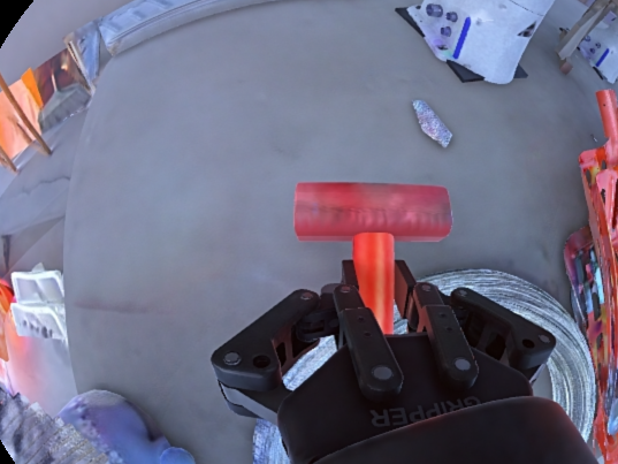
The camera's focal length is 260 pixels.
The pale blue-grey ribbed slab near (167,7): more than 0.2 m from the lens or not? yes
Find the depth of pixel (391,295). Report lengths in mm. Close to 149 mm.
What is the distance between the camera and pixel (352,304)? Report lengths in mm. Around 106 mm.
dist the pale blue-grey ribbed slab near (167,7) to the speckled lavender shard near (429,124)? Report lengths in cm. It comes to 58.0 cm.
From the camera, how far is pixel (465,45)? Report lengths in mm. About 262 mm from the camera.
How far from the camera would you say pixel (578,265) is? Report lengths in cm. Roughly 21.4 cm from the viewpoint.
